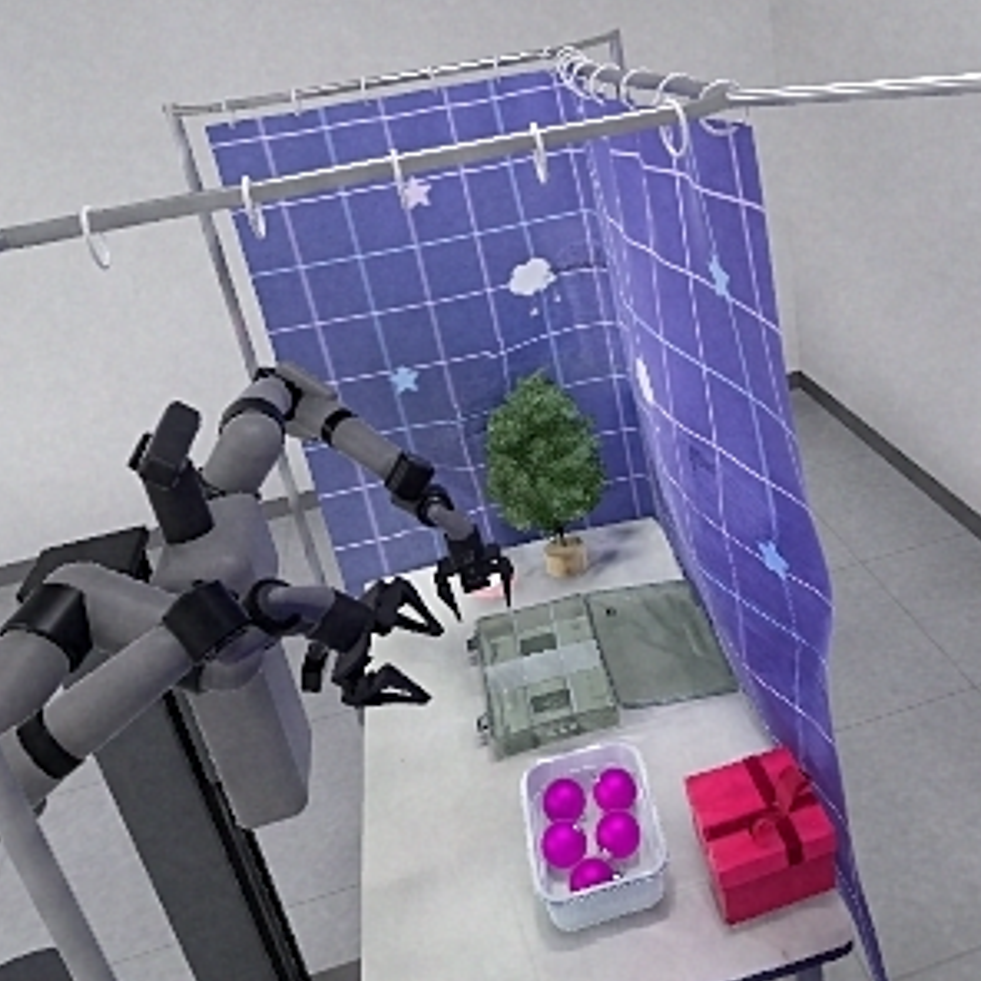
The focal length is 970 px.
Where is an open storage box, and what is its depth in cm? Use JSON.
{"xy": [674, 644], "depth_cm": 157.9}
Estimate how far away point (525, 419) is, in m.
1.67
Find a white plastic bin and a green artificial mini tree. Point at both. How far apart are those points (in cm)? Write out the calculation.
White plastic bin: pixel (538, 777), depth ≈ 130.4 cm
Green artificial mini tree: pixel (538, 419), depth ≈ 165.5 cm
Difference in the image plane ≈ 46.4 cm
Depth difference = 165.5 - 130.4 = 35.1 cm
Total distance = √(difference in the image plane² + depth difference²) = √(46.4² + 35.1²) = 58.2 cm
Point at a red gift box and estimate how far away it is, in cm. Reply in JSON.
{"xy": [763, 896], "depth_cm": 111.8}
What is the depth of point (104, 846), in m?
2.37
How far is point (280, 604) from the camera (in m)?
0.95
